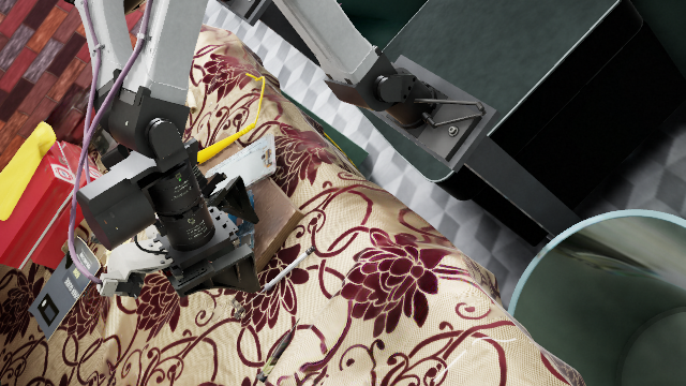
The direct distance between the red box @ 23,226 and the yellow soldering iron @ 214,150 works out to 1.6 feet.
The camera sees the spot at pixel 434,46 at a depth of 5.0 feet.
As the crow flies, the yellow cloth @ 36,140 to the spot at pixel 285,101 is 1.8 feet.
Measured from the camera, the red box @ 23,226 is 5.3 feet away.
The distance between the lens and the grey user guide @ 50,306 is 5.3 feet.
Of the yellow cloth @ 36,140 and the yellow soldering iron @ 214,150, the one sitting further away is the yellow cloth.
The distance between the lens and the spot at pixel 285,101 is 4.8 feet.
